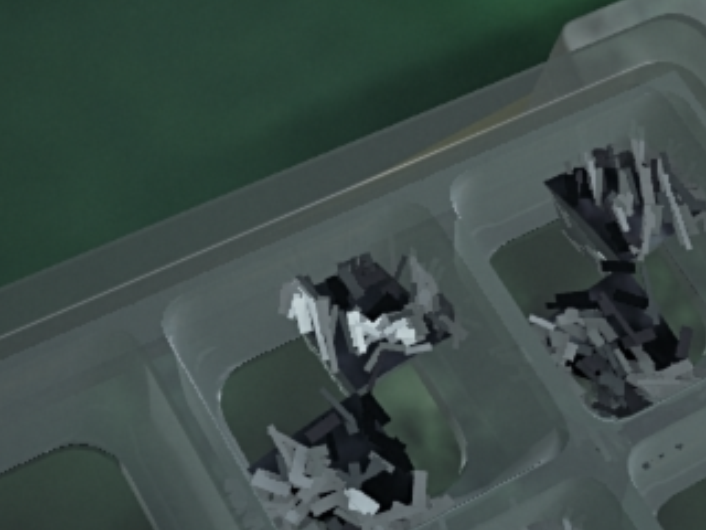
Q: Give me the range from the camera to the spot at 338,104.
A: 1.29 m
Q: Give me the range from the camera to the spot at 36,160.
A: 1.24 m
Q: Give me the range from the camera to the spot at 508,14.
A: 1.35 m
